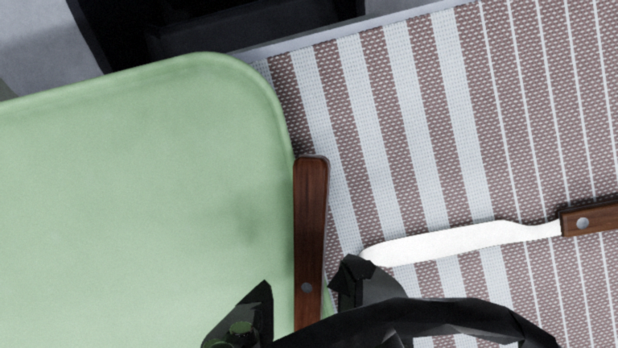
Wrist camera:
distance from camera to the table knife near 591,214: 21 centimetres
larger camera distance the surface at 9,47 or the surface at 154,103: the surface at 9,47
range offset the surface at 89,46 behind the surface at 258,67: 25 centimetres
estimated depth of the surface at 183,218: 22 centimetres
